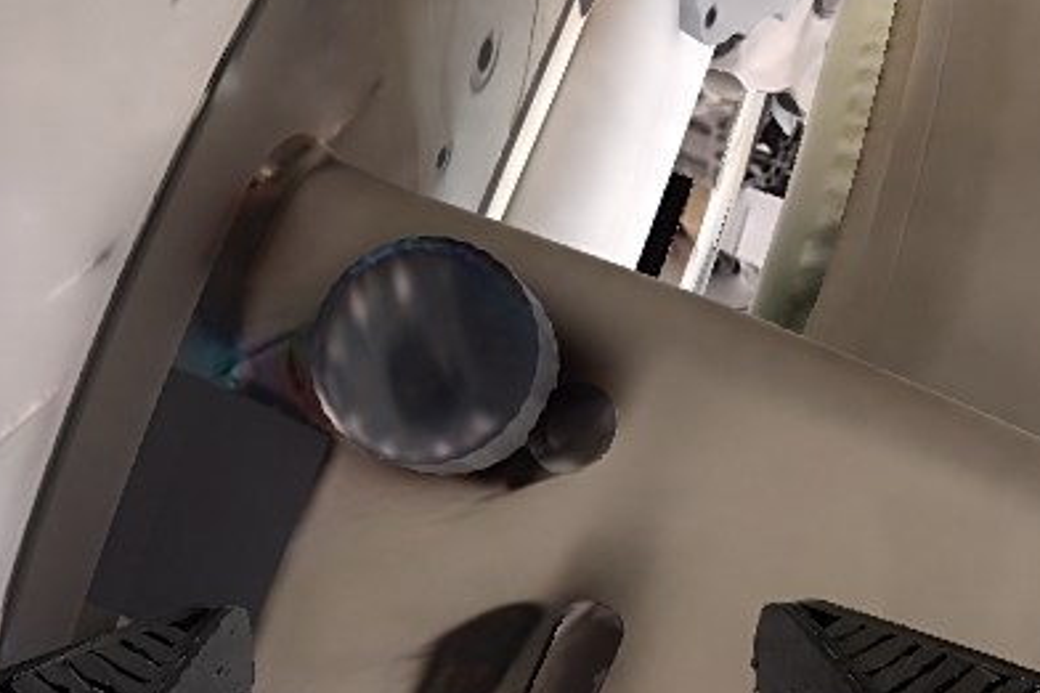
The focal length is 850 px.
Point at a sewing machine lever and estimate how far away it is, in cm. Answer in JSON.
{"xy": [577, 662], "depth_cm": 12.9}
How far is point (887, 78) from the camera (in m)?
0.192
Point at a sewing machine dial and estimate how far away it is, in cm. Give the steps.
Position in the image: (415, 357)
Endpoints: (326, 297), (540, 414)
Size in pixels = √((540 − 326)² + (414 − 297)²) = 244 px
True size ≈ 4.1 cm
Distance from the camera = focal length × true size / size in pixels = 850 × 4.1 / 244 = 14.3 cm
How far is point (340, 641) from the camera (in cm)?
15.2
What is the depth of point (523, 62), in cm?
30.4
